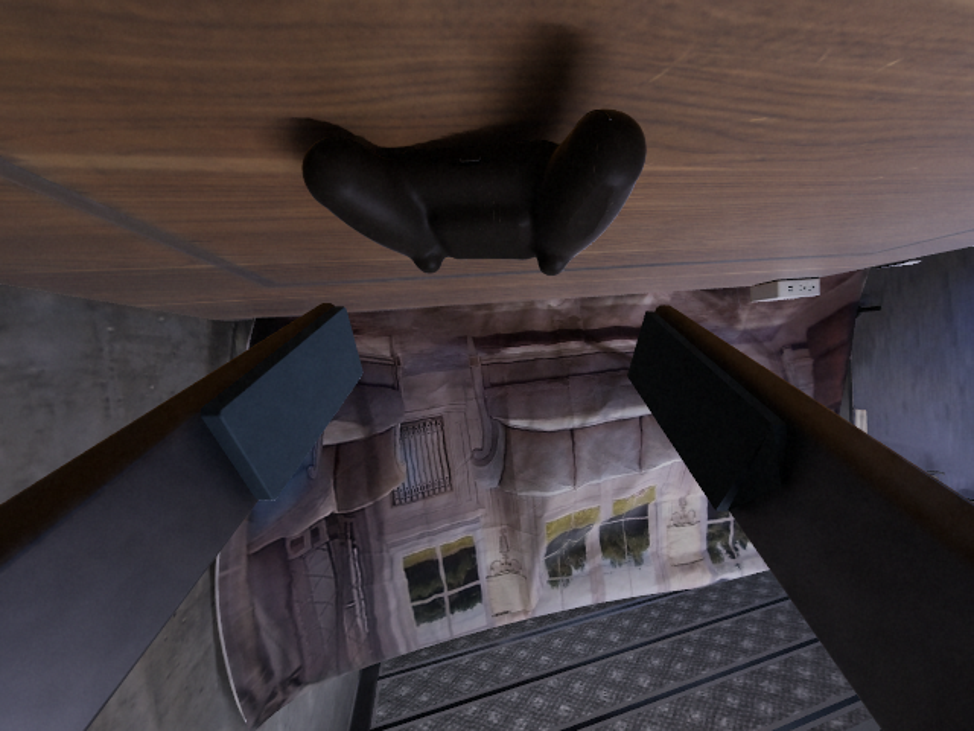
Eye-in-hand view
Input: Quick check: fingertips to the black game controller at (537, 209), along the approach axis, how far (millimeters)? Format: JSON
Output: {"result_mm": 108}
Input: How far is the black game controller at (537, 209) laterally from where the fingertips are (millimeters)? Format: JSON Use signs: + is right.
Output: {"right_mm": 22}
Input: What is the remaining forward travel for the fingers to reach the spot at (201, 145) (millimeters)? Format: JSON
Output: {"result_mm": 107}
Input: Relative to the gripper, how far over to the left or right is the spot at (615, 49) (millimeters)? Format: JSON Positive means right.
Output: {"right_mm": 47}
Input: Which direction and how far sideways to align the fingertips with the spot at (326, 160) (millimeters)? Format: JSON Count right as positive.
Output: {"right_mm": -79}
